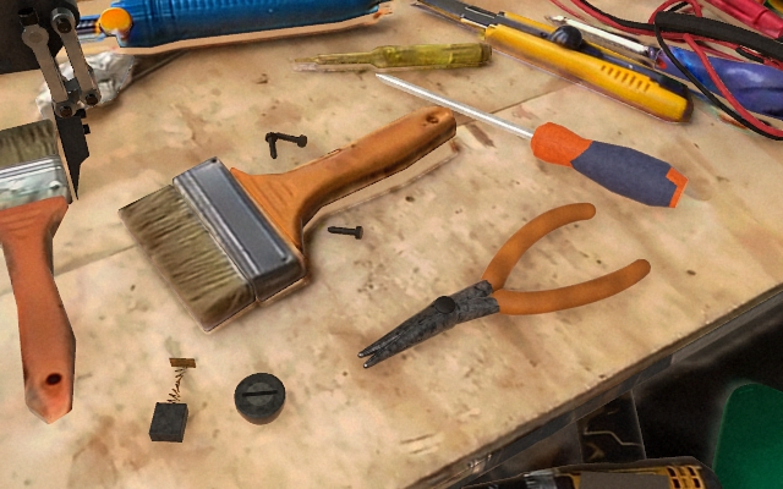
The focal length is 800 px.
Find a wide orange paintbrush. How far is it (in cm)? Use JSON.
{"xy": [237, 224], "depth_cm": 42.0}
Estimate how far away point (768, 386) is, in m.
0.585
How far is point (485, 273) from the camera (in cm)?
41.7
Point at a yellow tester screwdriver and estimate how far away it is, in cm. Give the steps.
Pixel: (376, 58)
Endpoints: (295, 60), (491, 52)
Apparent span = sqrt((491 - 295)^2 + (60 - 52)^2) = 196 px
Real span ≈ 13.3 cm
Distance = focal length * real span / apparent span = 800 * 13.3 / 196 = 54.3 cm
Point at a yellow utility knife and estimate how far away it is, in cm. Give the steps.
Pixel: (601, 64)
Endpoints: (549, 70), (568, 25)
Apparent span = sqrt((568 - 549)^2 + (70 - 25)^2) = 49 px
Real span ≈ 3.3 cm
Distance = focal length * real span / apparent span = 800 * 3.3 / 49 = 53.9 cm
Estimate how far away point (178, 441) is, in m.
0.359
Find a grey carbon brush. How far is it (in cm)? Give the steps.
Pixel: (173, 430)
Endpoints: (164, 441), (179, 374)
Apparent span = sqrt((179 - 164)^2 + (441 - 374)^2) = 69 px
Real span ≈ 3.3 cm
Distance = focal length * real span / apparent span = 800 * 3.3 / 69 = 38.3 cm
